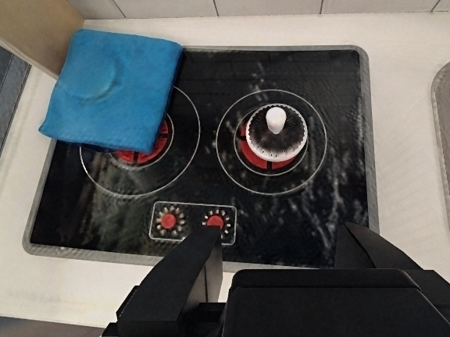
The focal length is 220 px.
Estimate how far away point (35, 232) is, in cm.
17.7
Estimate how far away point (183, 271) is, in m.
0.06
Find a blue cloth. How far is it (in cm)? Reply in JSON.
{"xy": [100, 76], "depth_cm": 19.7}
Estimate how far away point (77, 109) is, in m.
0.19
